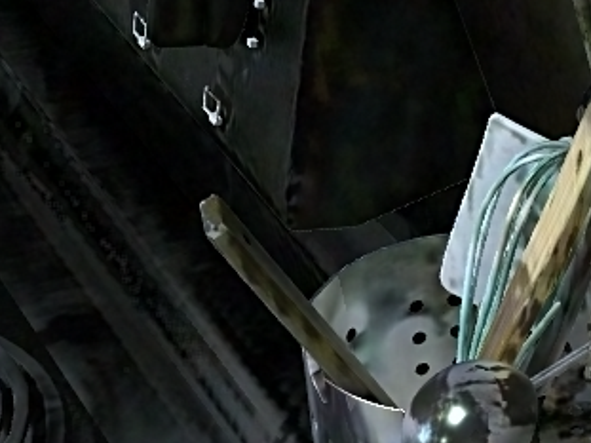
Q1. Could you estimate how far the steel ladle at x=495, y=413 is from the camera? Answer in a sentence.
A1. The range from the camera to the steel ladle at x=495, y=413 is 99.0 cm.

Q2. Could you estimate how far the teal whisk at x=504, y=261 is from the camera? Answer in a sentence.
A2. The range from the camera to the teal whisk at x=504, y=261 is 111.4 cm.

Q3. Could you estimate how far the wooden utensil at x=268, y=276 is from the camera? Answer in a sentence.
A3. The range from the camera to the wooden utensil at x=268, y=276 is 103.4 cm.

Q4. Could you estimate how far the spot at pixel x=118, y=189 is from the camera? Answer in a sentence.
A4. The range from the camera to the spot at pixel x=118, y=189 is 142.1 cm.

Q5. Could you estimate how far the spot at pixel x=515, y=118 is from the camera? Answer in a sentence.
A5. The range from the camera to the spot at pixel x=515, y=118 is 122.5 cm.

